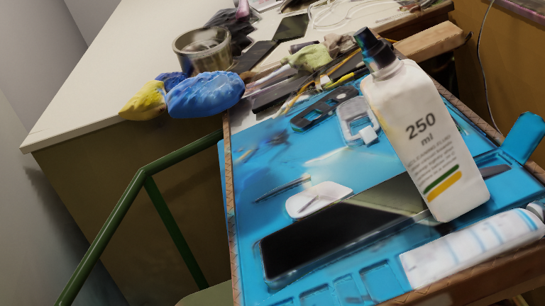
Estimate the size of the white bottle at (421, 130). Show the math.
True size ≈ 16.2 cm
Edges: (385, 66), (467, 211)
Apparent size = √((467 − 385)² + (211 − 66)²) = 167 px
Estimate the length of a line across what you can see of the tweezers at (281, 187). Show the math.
True size ≈ 7.7 cm
Edges: (256, 199), (310, 175)
Apparent size = √((310 − 256)² + (199 − 175)²) = 59 px
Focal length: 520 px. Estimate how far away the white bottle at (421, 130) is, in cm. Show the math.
Distance from the camera = focal length × true size ÷ apparent size = 520 × 16.2 ÷ 167 = 50.4 cm
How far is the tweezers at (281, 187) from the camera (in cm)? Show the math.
Distance from the camera = focal length × true size ÷ apparent size = 520 × 7.7 ÷ 59 = 67.9 cm
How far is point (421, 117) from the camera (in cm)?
46.3
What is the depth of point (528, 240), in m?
0.44
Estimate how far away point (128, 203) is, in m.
0.89
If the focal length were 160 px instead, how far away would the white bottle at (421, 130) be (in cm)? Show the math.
Distance from the camera = focal length × true size ÷ apparent size = 160 × 16.2 ÷ 167 = 15.5 cm
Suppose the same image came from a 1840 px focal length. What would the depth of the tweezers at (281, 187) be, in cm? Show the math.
Distance from the camera = focal length × true size ÷ apparent size = 1840 × 7.7 ÷ 59 = 240.1 cm
